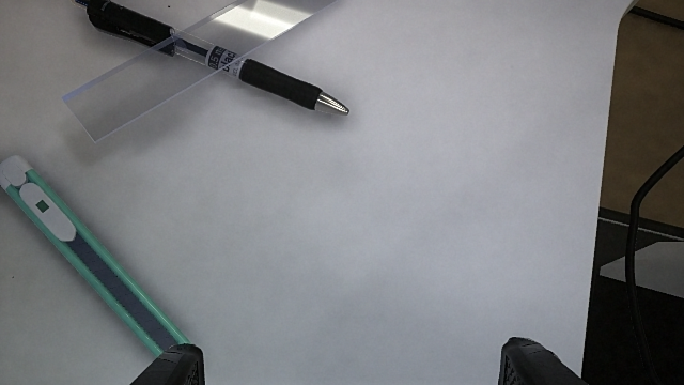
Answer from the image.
the clear ruler at (x=234, y=41) or the spot at (x=623, y=91) farther away	The spot at (x=623, y=91)
the spot at (x=587, y=362) or the spot at (x=294, y=140) farther away	The spot at (x=587, y=362)
the spot at (x=674, y=73) or the turquoise knife at (x=70, y=225) farther away	The spot at (x=674, y=73)
the spot at (x=552, y=67) or the spot at (x=644, y=142) farther away	The spot at (x=644, y=142)
point-to-point distance the clear ruler at (x=234, y=41)–the turquoise knife at (x=70, y=225)	11.4 cm
viewer distance to the spot at (x=680, y=45)	122.9 cm
distance from the spot at (x=623, y=91) to the spot at (x=680, y=45)	13.7 cm
